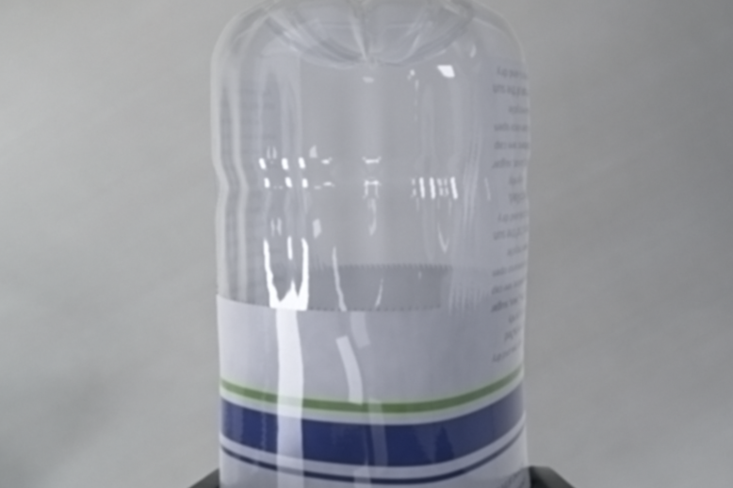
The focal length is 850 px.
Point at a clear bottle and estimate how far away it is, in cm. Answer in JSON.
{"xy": [397, 133], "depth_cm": 13.9}
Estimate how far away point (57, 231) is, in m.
0.25
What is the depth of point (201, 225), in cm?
25.5
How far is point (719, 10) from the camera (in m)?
0.24
